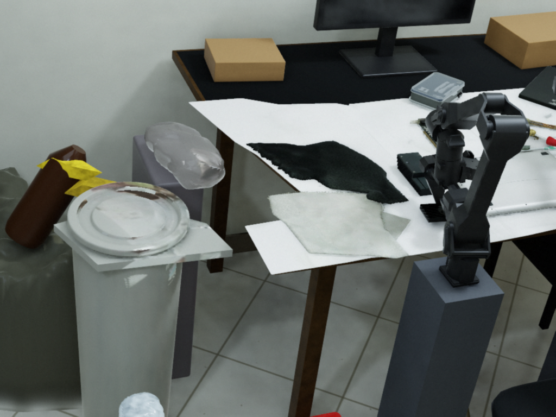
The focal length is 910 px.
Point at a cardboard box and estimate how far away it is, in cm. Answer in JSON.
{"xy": [225, 63], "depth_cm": 251.2}
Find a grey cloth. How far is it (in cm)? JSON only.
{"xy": [318, 228], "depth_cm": 199.6}
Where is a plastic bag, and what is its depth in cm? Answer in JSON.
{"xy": [203, 158], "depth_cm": 223.3}
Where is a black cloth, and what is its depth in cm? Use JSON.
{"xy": [323, 163], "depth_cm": 222.1}
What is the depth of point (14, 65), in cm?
256.3
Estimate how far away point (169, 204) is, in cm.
221.7
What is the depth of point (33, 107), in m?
2.654
